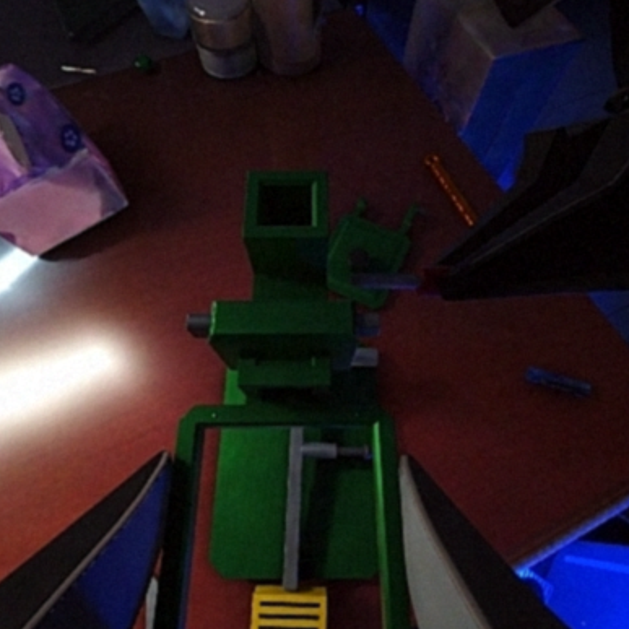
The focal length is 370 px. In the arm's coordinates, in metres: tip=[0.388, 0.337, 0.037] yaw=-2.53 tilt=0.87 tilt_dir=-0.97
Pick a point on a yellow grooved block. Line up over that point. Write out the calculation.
Yellow grooved block: pixel (286, 613)
Where the gripper would land: (301, 469)
Offset right in the picture ≈ -0.007 m
Offset up in the picture ≈ -0.076 m
Picture right, in the arm's axes = (cos(yaw), sin(yaw)) = (cos(-2.53), sin(-2.53)) = (-0.819, -0.574)
Picture up, in the arm's axes = (-sin(yaw), cos(yaw)) = (0.574, -0.819)
Move = offset right × picture right + offset up × picture up = -0.007 × (-0.819, -0.574) + (-0.076) × (0.574, -0.819) = (-0.038, 0.066) m
Target = tip + move = (0.388, 0.337) + (-0.038, 0.066) = (0.350, 0.403) m
Distance to move = √((-0.038)² + 0.066²) = 0.076 m
Lined up before the move (within 0.02 m)? 0.076 ≥ 0.02, so no
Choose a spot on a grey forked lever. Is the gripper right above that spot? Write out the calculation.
Grey forked lever: pixel (293, 509)
Where the gripper would land: (301, 469)
Offset right in the picture ≈ -0.005 m
Offset up in the picture ≈ -0.022 m
Picture right, in the arm's axes = (cos(yaw), sin(yaw)) = (cos(-2.53), sin(-2.53)) = (-0.819, -0.574)
Picture up, in the arm's axes = (-sin(yaw), cos(yaw)) = (0.574, -0.819)
Move = offset right × picture right + offset up × picture up = -0.005 × (-0.819, -0.574) + (-0.022) × (0.574, -0.819) = (-0.009, 0.021) m
Target = tip + move = (0.388, 0.337) + (-0.009, 0.021) = (0.379, 0.358) m
Distance to move = √((-0.009)² + 0.021²) = 0.023 m
Lined up (within 0.02 m)? 0.023 ≥ 0.02, so no
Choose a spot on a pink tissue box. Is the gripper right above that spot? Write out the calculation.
Pink tissue box: pixel (38, 199)
Where the gripper would land: (301, 469)
Offset right in the picture ≈ -0.208 m
Offset up in the picture ≈ 0.195 m
Picture right, in the arm's axes = (cos(yaw), sin(yaw)) = (cos(-2.53), sin(-2.53)) = (-0.819, -0.574)
Picture up, in the arm's axes = (-sin(yaw), cos(yaw)) = (0.574, -0.819)
Move = offset right × picture right + offset up × picture up = -0.208 × (-0.819, -0.574) + 0.195 × (0.574, -0.819) = (0.282, -0.040) m
Target = tip + move = (0.388, 0.337) + (0.282, -0.040) = (0.670, 0.297) m
Distance to move = √(0.282² + (-0.040)²) = 0.285 m
Lined up (within 0.02 m)? 0.285 ≥ 0.02, so no
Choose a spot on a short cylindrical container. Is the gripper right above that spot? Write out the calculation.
Short cylindrical container: pixel (216, 5)
Where the gripper would land: (301, 469)
Offset right in the picture ≈ -0.087 m
Offset up in the picture ≈ 0.410 m
Picture right, in the arm's axes = (cos(yaw), sin(yaw)) = (cos(-2.53), sin(-2.53)) = (-0.819, -0.574)
Picture up, in the arm's axes = (-sin(yaw), cos(yaw)) = (0.574, -0.819)
Move = offset right × picture right + offset up × picture up = -0.087 × (-0.819, -0.574) + 0.410 × (0.574, -0.819) = (0.307, -0.286) m
Target = tip + move = (0.388, 0.337) + (0.307, -0.286) = (0.695, 0.051) m
Distance to move = √(0.307² + (-0.286)²) = 0.420 m
Lined up (within 0.02 m)? 0.420 ≥ 0.02, so no
